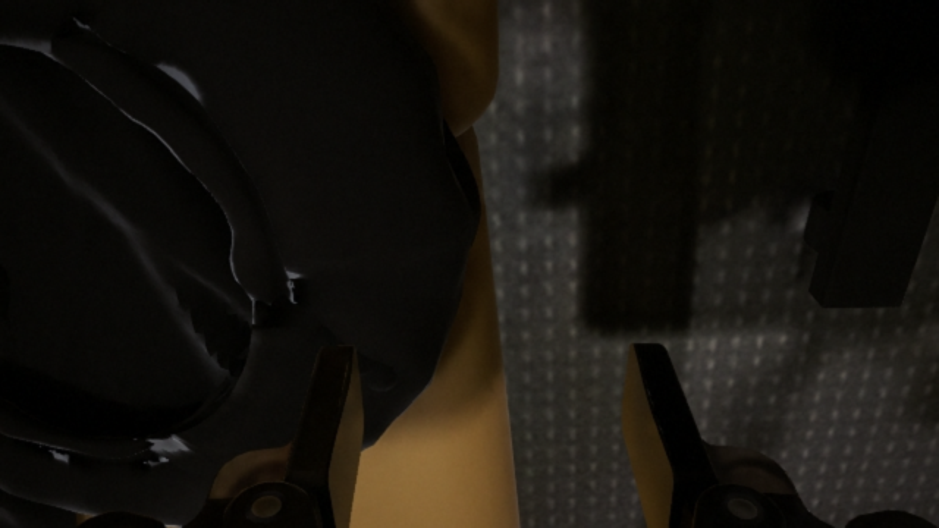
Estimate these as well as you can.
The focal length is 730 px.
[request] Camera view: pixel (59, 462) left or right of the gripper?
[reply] left
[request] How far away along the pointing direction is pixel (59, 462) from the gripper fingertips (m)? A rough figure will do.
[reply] 0.05
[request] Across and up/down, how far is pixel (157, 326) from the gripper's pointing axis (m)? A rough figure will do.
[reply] 0.11 to the left; 0.04 down
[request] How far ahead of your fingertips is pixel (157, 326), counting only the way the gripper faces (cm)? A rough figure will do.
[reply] 8
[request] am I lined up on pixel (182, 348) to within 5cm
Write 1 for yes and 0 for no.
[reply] 0
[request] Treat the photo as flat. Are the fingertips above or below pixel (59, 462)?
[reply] above
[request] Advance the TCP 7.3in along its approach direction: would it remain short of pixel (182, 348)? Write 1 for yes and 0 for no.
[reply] 0
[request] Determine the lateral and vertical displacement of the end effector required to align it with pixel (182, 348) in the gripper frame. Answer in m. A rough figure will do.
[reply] 0.10 to the left; 0.05 down
